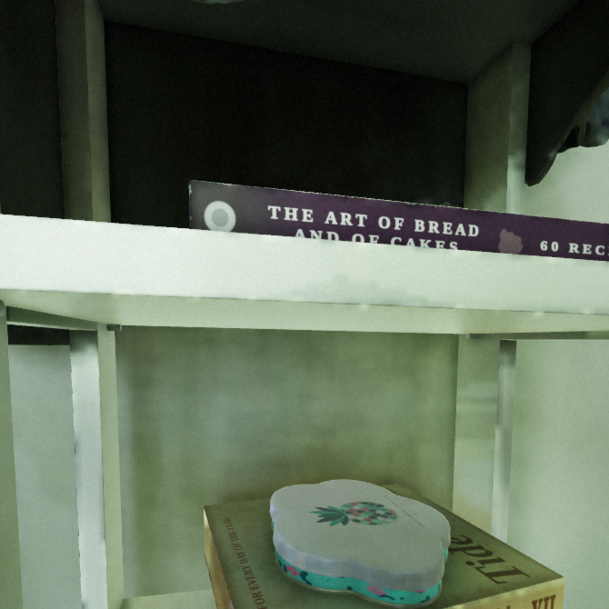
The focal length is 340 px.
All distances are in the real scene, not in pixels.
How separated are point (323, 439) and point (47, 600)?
0.31 meters

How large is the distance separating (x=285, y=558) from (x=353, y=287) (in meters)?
0.16

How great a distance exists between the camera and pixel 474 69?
339 mm

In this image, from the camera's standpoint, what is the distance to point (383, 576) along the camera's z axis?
5.82 inches

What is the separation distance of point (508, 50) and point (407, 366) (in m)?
0.25

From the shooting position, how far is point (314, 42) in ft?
0.98

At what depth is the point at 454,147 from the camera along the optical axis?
0.35m

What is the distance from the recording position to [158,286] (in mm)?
79

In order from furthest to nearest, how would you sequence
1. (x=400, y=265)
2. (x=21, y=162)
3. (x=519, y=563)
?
(x=519, y=563) > (x=21, y=162) > (x=400, y=265)

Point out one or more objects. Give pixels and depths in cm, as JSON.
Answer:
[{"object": "flower-shaped box", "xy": [305, 527], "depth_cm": 18.0}, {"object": "flower shaped trinket box", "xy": [361, 592], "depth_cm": 15.1}]

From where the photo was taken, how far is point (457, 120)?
351 mm

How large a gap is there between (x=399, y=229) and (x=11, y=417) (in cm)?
14.6

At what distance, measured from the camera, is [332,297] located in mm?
92

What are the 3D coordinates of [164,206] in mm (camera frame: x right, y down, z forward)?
(-110, -70, 263)

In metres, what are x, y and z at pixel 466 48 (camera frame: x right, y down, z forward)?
(0.117, -0.185, 0.318)

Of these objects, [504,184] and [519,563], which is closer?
[519,563]

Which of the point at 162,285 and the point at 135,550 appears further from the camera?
the point at 135,550

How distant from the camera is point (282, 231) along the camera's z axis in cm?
11.3
